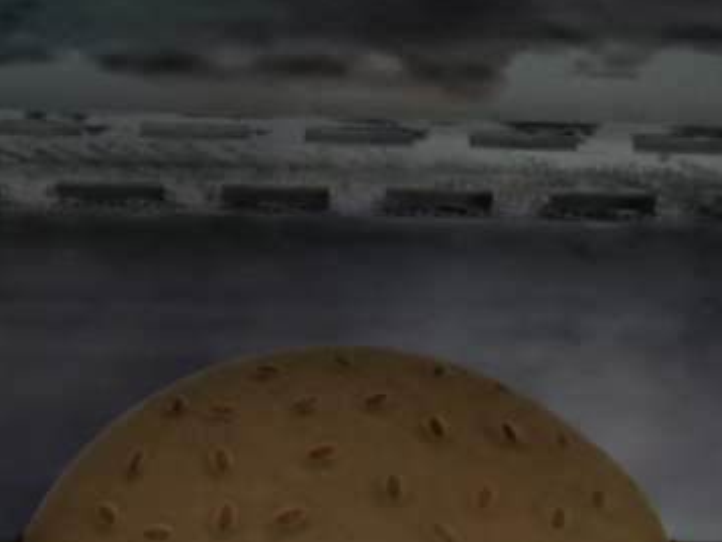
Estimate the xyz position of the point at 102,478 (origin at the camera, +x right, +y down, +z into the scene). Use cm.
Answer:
(-2.3, 1.9, 12.7)

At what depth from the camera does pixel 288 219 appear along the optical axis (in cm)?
23.7

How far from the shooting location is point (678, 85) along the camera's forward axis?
25.6 cm

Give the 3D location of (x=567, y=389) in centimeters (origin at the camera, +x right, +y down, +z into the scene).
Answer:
(3.2, 1.8, 22.1)

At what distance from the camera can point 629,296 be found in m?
0.231

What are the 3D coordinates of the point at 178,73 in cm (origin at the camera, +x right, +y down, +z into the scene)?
(-3.3, -3.5, 25.4)

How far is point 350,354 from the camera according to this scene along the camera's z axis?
0.137 m

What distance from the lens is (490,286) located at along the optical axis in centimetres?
23.1

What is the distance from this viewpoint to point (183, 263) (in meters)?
0.231

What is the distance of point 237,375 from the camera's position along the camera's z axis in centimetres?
13.4

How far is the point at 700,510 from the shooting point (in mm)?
211

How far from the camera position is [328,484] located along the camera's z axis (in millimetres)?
122
